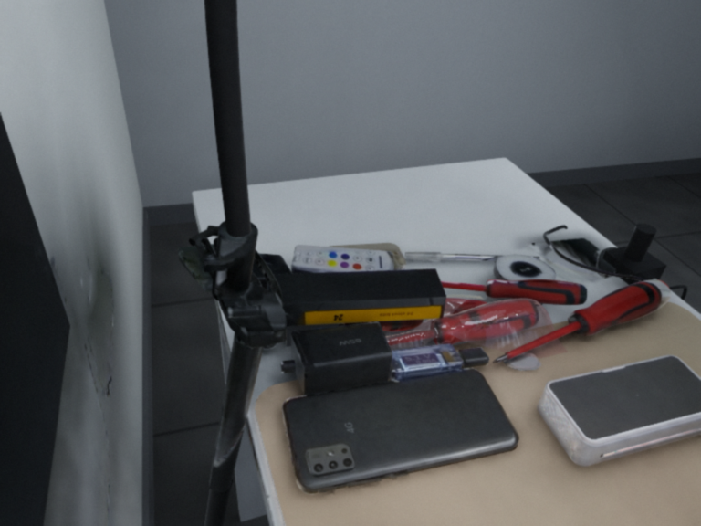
what is distance of the black box at column 347, row 305 to the camera 44.1 cm
please estimate depth for the dark grey phone at column 349, row 419 39.7 cm
dist the black charger block at column 343, row 358 to the dark grey phone at column 349, row 419? 4.4 cm
Checking: how far is the spot at pixel column 173, row 315 from my camera right now? 154.6 cm
